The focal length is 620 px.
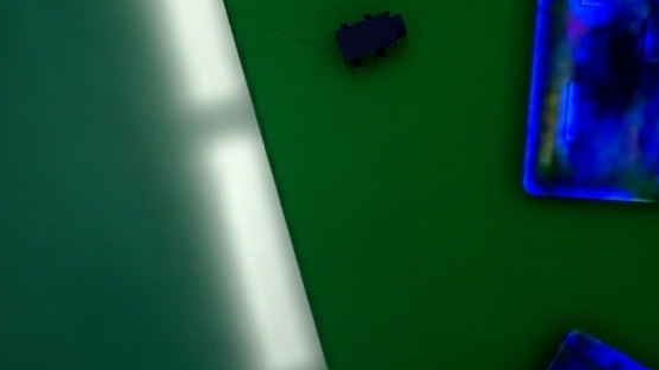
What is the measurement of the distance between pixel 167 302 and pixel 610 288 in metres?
0.088

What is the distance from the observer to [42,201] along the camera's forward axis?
0.395 ft

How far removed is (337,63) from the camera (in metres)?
0.123

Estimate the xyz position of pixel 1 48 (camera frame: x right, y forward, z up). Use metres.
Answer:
(-0.063, 0.119, 0.027)

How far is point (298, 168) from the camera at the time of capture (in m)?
0.124

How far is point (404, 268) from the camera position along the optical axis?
0.125 m

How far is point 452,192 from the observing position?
12.4cm

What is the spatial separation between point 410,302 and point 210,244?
4.1 cm

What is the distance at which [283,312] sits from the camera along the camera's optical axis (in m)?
0.121

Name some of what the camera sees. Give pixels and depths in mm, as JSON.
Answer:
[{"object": "earphone jack", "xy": [361, 39], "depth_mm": 118}]

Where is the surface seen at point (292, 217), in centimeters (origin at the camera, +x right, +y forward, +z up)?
(-0.7, 12.4, -0.6)

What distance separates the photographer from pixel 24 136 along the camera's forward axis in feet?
0.393

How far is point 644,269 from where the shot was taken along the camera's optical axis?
12.5 cm

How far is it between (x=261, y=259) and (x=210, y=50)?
0.042m

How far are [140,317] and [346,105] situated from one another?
0.058 m
